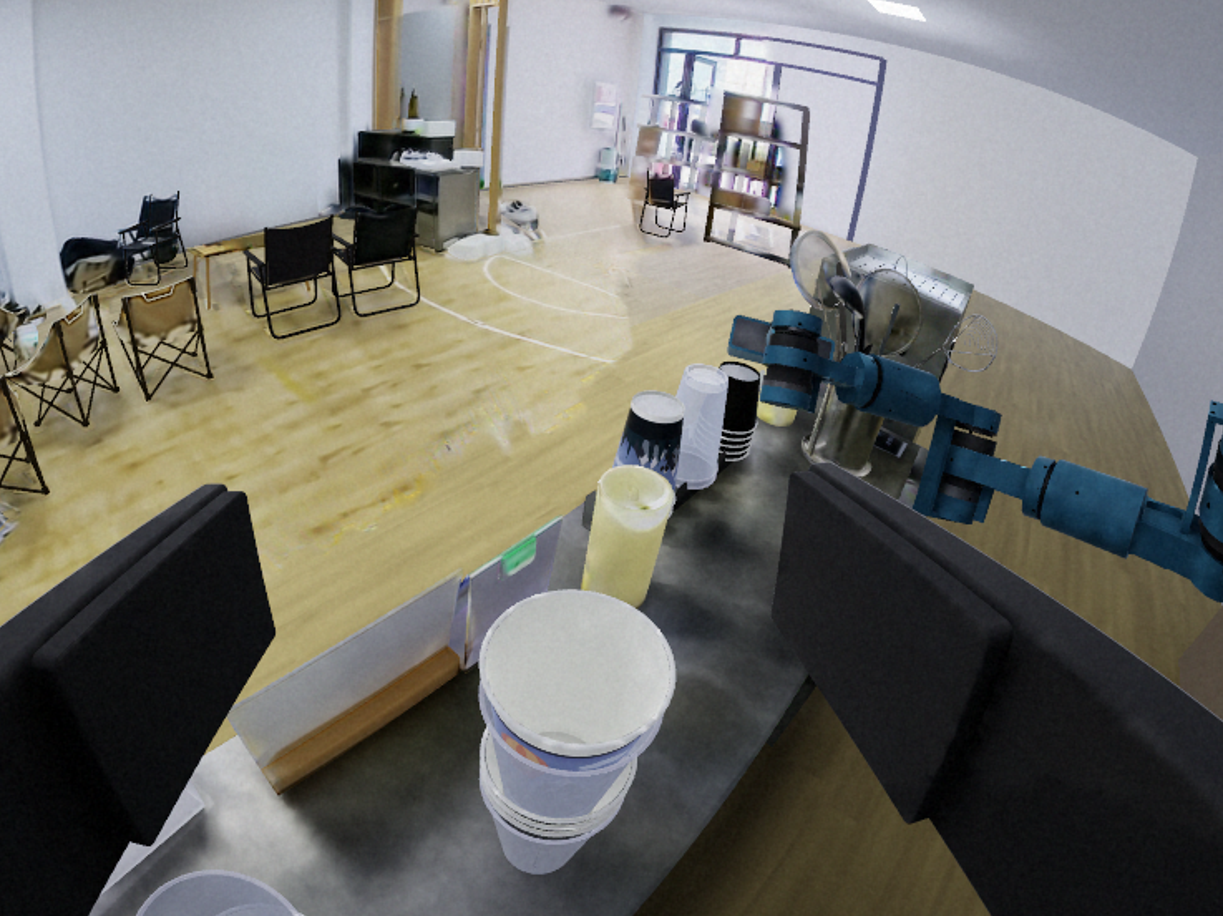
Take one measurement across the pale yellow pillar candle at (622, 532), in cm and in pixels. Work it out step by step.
Physical size ≈ 6.9 cm
Opposite edges: (592, 525), (660, 542)
Size in the image = √((660 - 592)² + (542 - 525)²) = 70 px
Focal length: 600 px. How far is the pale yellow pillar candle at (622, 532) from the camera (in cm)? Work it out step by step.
Depth = focal length × physical size / size in the image = 600 × 6.9 / 70 = 59.1 cm
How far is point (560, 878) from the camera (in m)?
0.385
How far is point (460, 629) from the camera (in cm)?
59.0
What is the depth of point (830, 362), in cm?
58.4
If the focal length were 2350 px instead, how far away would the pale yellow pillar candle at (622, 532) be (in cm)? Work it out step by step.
Depth = focal length × physical size / size in the image = 2350 × 6.9 / 70 = 231.6 cm
